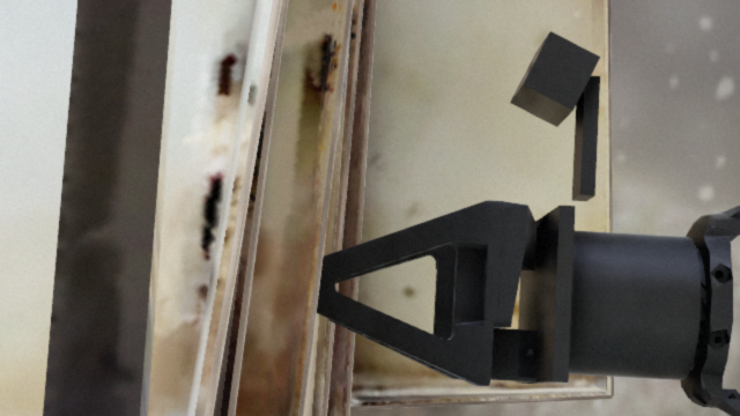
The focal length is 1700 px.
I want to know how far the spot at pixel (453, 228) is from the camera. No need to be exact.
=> 24 inches
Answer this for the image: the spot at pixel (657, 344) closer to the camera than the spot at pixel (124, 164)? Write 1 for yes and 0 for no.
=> 0
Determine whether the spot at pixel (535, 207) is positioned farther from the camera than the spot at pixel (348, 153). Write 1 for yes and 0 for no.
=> 1
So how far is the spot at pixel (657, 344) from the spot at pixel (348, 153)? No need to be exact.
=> 7 inches
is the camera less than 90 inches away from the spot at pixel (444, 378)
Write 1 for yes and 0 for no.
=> 1
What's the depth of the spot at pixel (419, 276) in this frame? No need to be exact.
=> 38 inches
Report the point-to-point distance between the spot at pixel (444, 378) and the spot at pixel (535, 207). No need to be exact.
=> 4 inches
